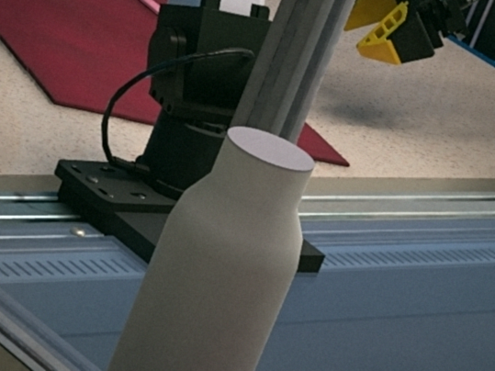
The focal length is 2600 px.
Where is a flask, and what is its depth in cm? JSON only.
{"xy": [207, 308], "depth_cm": 132.1}
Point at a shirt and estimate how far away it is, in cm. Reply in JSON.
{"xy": [72, 51], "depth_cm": 235.6}
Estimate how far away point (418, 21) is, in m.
2.40
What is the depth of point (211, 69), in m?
2.00
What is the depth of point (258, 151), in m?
1.32
